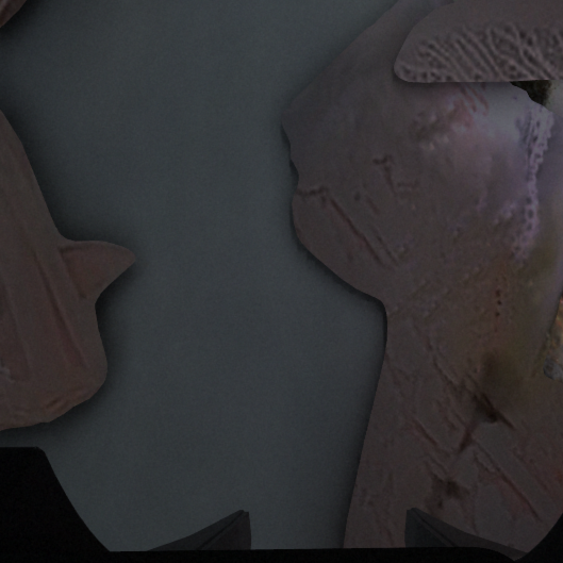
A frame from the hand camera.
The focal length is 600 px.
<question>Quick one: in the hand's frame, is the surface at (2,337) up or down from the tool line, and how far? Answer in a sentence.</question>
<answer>Move 1.8cm up.</answer>
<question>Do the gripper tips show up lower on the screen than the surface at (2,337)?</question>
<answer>Yes.</answer>
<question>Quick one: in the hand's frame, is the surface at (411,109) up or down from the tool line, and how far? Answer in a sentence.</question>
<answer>Move 7.8cm up.</answer>
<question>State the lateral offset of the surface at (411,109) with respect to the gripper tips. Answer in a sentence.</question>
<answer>I'd say 3.3cm to the right.</answer>
